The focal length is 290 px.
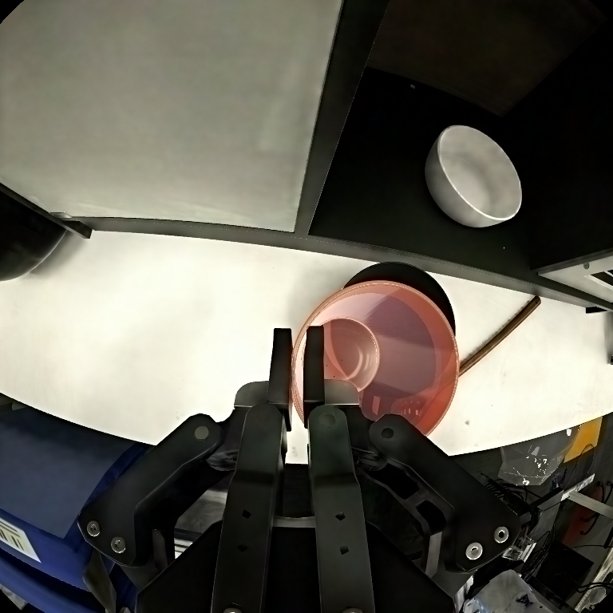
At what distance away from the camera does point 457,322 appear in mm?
351

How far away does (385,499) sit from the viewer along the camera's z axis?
116.4 centimetres

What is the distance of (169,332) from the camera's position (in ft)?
1.023

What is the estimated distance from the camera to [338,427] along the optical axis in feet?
0.260

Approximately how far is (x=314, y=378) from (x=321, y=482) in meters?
0.038

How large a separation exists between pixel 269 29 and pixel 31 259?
0.360 meters

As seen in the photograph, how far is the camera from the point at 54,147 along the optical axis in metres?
0.110

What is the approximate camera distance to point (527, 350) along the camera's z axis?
362 millimetres

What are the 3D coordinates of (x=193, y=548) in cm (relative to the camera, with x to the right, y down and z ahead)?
(-2.9, 6.2, 5.1)

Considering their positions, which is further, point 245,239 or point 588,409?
point 588,409

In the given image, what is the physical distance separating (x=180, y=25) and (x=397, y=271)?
0.878 ft

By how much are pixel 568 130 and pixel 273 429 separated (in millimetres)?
420

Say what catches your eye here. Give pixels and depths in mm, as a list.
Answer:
- wooden spoon [507,332]: 345 mm
- white bowl [464,161]: 284 mm

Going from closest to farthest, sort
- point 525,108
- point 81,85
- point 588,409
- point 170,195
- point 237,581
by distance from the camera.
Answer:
point 237,581 < point 81,85 < point 170,195 < point 525,108 < point 588,409

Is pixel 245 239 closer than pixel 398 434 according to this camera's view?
No

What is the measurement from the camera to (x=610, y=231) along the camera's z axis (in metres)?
0.161

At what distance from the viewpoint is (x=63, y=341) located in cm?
29.2

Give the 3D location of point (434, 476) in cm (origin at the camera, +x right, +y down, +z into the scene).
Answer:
(3.6, 4.7, 6.5)
